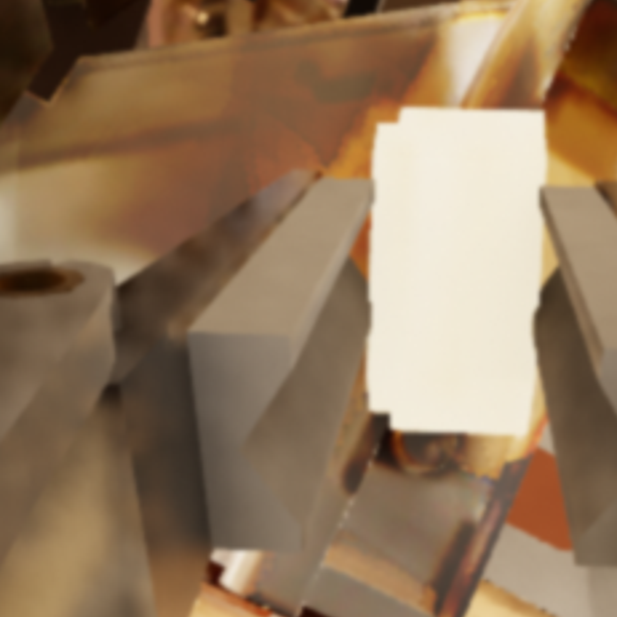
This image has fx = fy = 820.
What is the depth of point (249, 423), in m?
0.063
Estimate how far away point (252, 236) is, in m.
0.081
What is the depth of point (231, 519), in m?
0.067
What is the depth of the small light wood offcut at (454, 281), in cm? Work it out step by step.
Actual size ≈ 4.7 cm
Opposite edges: (448, 432), (461, 109)
Size in the image = √((461 − 448)² + (432 − 109)²) = 323 px
Distance = focal length × actual size ÷ size in the image = 820 × 4.7 ÷ 323 = 11.9 cm
